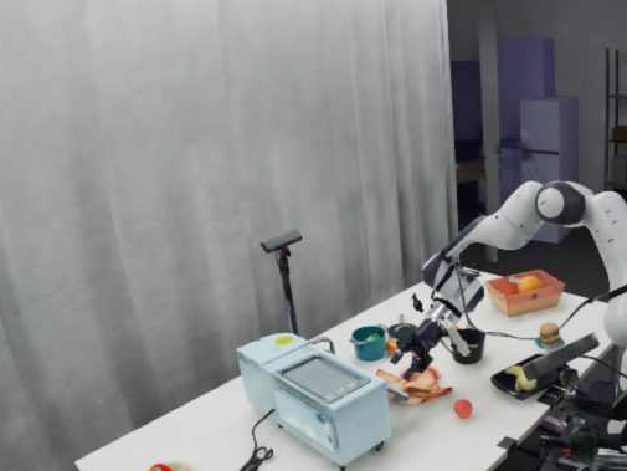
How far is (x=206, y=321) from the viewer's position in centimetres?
200.3

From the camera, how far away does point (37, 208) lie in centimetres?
164.1

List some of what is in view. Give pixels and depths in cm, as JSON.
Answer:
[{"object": "light blue toaster oven", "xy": [378, 405], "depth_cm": 138.4}, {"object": "metal tray", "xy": [327, 379], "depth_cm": 144.5}]

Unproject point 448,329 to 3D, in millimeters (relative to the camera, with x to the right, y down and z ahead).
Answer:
(355, 248, 1474)

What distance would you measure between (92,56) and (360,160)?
3.611 feet

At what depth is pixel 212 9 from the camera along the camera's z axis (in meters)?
1.769

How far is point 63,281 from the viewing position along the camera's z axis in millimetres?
1725

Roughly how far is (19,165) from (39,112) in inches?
6.53

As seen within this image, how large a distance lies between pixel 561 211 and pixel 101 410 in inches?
62.69

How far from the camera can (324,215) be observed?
217.4cm

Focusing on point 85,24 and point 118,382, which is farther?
point 118,382

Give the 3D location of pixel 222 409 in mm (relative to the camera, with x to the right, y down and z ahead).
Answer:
(-291, 530, 1724)

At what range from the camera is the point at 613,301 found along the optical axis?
111.3 cm

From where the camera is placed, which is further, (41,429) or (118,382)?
(118,382)

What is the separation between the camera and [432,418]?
5.023 ft

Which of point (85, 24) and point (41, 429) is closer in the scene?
point (85, 24)

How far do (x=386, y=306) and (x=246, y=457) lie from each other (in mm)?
996

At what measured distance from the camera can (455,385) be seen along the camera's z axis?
1.670m
